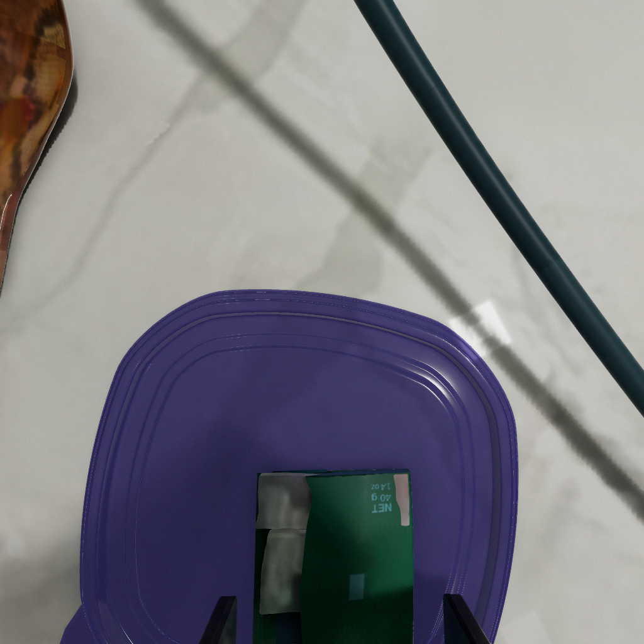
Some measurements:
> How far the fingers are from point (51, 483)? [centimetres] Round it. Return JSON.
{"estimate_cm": 13}
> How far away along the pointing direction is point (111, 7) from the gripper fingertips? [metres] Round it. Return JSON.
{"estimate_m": 0.02}
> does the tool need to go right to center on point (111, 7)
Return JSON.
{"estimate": false}
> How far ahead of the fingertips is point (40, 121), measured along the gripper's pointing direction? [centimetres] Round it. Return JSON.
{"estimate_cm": 1}
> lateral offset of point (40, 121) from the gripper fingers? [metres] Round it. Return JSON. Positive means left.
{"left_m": 0.12}
